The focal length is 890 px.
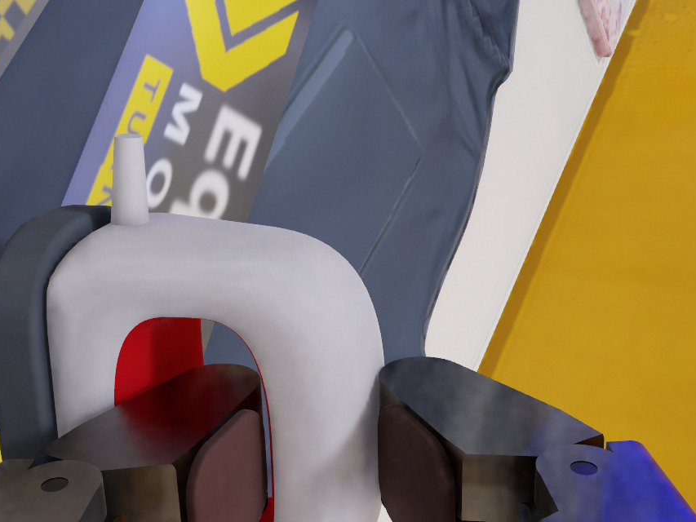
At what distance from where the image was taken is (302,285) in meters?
0.20

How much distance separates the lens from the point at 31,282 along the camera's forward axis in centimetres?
20.0

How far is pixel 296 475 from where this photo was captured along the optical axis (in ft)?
0.66

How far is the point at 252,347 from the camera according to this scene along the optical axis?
196 millimetres

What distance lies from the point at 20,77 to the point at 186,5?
7.4 cm

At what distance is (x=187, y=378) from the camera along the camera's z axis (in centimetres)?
20.9

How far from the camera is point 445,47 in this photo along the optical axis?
48.4 centimetres

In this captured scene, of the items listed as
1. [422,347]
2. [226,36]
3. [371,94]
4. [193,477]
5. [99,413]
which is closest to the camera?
[193,477]

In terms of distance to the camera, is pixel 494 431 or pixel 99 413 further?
pixel 99 413

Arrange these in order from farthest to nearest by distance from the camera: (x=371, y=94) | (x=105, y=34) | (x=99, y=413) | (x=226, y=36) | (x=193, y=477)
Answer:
(x=371, y=94)
(x=226, y=36)
(x=105, y=34)
(x=99, y=413)
(x=193, y=477)

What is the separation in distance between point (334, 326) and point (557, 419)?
5.1 cm

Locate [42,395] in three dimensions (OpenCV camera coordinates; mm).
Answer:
(-70, 31, 202)

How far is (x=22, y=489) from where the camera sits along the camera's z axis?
163 mm

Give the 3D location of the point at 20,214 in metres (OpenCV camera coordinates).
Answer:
(-0.098, -0.014, 0.264)

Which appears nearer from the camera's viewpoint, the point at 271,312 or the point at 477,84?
the point at 271,312

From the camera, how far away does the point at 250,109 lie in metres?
0.34

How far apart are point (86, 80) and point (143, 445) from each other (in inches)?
5.64

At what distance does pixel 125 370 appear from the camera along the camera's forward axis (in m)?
0.20

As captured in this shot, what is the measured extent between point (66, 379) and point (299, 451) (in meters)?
0.06

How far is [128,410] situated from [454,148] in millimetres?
344

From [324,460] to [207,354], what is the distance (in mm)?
153

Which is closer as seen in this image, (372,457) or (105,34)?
(372,457)

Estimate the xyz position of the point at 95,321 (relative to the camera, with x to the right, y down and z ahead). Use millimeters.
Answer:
(-56, 14, 198)
